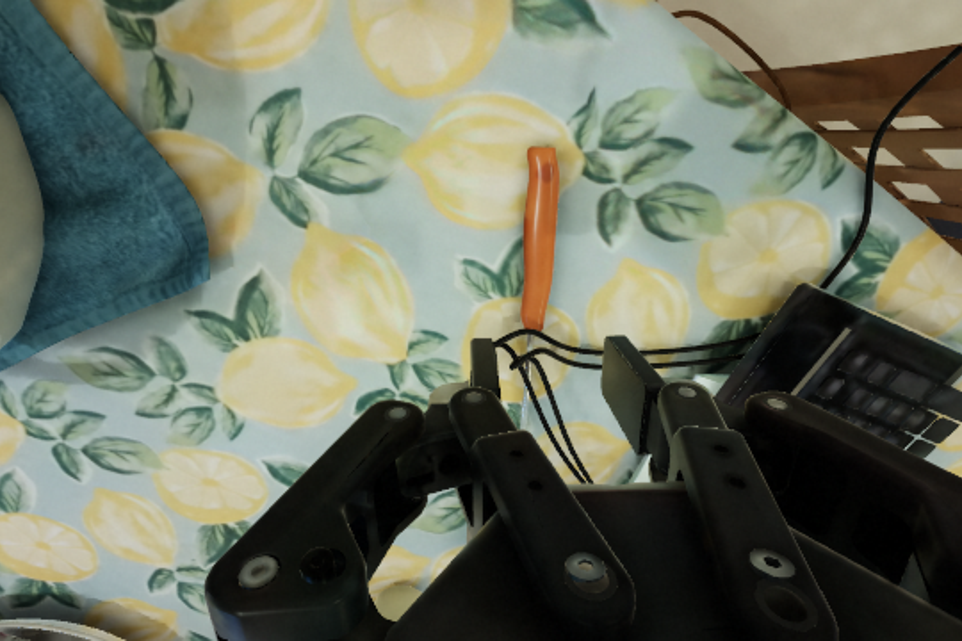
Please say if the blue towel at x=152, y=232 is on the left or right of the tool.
Left.

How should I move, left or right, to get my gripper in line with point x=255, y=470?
Left.

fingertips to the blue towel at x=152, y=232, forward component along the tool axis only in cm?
11.6 cm.

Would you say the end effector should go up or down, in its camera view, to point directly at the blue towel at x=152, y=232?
Up.

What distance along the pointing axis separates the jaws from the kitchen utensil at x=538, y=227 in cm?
11.6 cm.

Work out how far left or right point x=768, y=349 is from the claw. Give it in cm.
Right: 14.6 cm.

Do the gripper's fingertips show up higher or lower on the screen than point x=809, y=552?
Higher.

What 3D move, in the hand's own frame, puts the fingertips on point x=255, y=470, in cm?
Left: 17.1 cm, down: 15.3 cm and forward: 13.9 cm.

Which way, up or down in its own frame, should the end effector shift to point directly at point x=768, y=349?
Down.

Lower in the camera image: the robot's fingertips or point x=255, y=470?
Point x=255, y=470.

